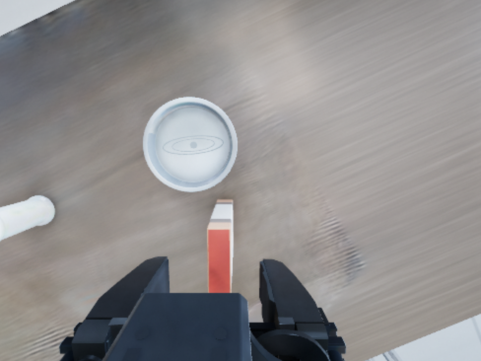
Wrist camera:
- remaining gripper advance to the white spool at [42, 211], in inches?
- Estimated 3.1 inches.
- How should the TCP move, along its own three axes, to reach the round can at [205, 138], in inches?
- Shift 0.4 inches left, 3.1 inches up and 1.4 inches forward.
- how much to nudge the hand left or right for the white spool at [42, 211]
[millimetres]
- 169 millimetres left.
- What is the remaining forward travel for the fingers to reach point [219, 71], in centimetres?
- 9.2 centimetres along the approach axis.
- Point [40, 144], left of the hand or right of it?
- Left, judging by the image.
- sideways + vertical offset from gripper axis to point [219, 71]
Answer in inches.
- The sideways and vertical offset from the gripper's axis to point [219, 71] is 0.1 inches left and 5.5 inches up.
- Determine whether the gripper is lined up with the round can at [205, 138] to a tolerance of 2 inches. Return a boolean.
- False
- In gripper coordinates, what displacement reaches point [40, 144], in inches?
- The hand-frame displacement from the fingertips to point [40, 144] is 6.9 inches left, 2.8 inches up and 3.6 inches forward.
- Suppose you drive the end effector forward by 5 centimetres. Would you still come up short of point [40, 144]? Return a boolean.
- True
